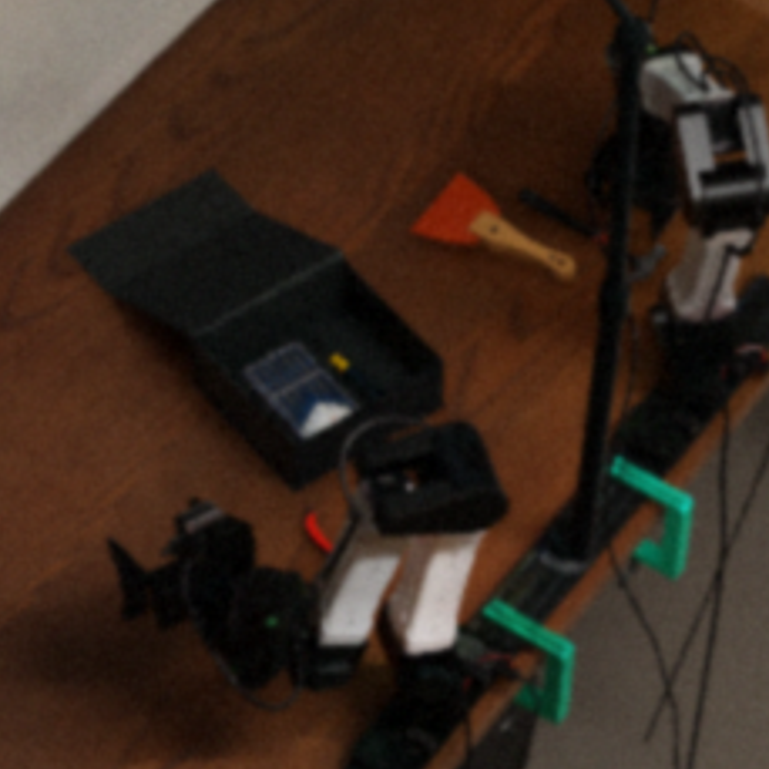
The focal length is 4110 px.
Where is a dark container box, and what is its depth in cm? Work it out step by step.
Pixel: (196, 240)
Edge pixels: (193, 385), (338, 248)
Size in the image = sqrt((338 - 193)**2 + (385 - 248)**2) = 199 px
True size ~ 21.6 cm
Depth = focal length * true size / size in the image = 4110 * 21.6 / 199 = 446.1 cm
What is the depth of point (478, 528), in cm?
389.6
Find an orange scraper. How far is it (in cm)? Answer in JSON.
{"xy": [455, 213], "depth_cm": 460.6}
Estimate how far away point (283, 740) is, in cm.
416.2
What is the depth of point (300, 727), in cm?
417.4
